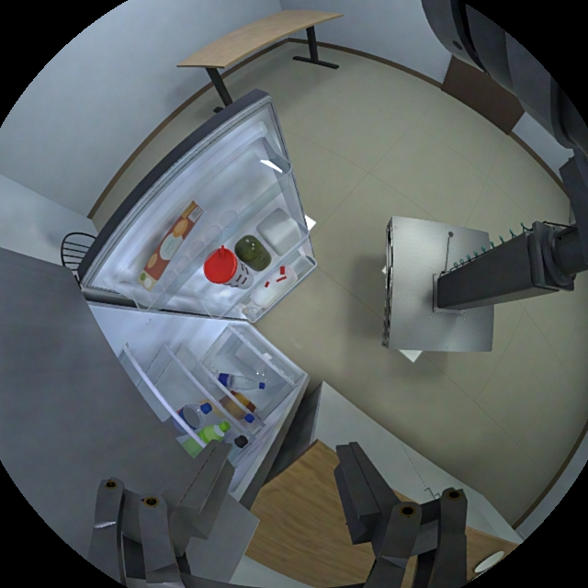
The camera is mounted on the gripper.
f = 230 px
Operator: How far into the scene is the surface at (x=286, y=270), counting from the camera (cm)? Tell me briefly.
Robot: 105.8 cm.
Operator: How far into the scene is the food pack at pixel (x=192, y=220), counting from the camera (cm)? Tell me briefly.
Robot: 43.4 cm.
Operator: How far into the scene is the dark green rounded cylinder at pixel (x=248, y=255), counting from the camera (cm)? Tell me briefly.
Robot: 62.8 cm.
Operator: How far into the scene is the white rounded block at pixel (x=285, y=226), counting from the camera (cm)? Tell me briefly.
Robot: 66.5 cm.
Operator: How far into the scene is the surface at (x=232, y=107), counting from the camera (cm)? Tell me briefly.
Robot: 33.2 cm.
